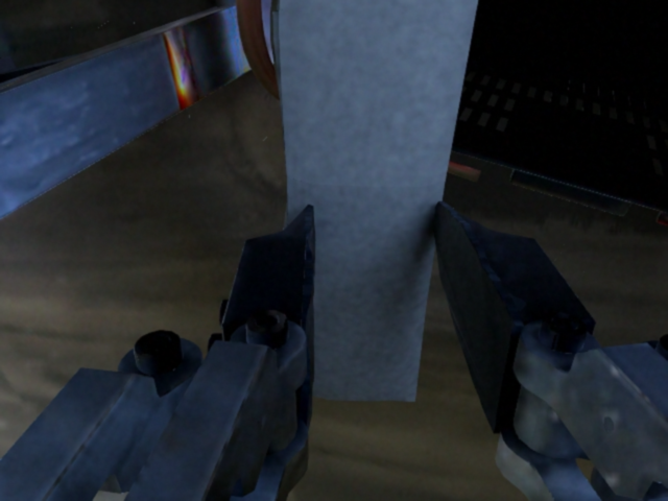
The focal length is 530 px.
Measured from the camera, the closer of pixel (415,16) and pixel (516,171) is pixel (415,16).
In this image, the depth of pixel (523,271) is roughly 8.5 cm.
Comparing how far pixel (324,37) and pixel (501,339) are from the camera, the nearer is pixel (501,339).
